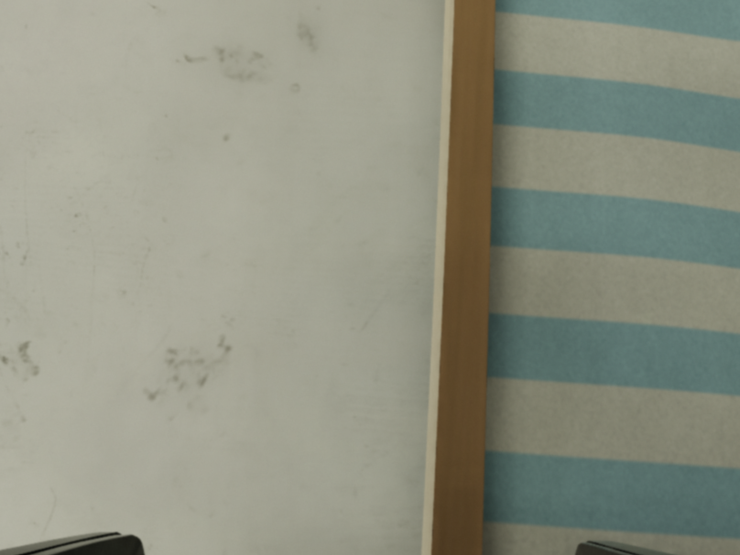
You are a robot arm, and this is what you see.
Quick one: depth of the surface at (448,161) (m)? 0.211 meters.
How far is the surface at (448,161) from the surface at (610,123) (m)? 0.068 meters.
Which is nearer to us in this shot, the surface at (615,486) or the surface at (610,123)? The surface at (615,486).
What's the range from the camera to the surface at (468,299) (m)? 0.197 meters.
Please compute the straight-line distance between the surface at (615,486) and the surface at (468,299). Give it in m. 0.067 meters.
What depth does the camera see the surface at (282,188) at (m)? 0.345 meters.
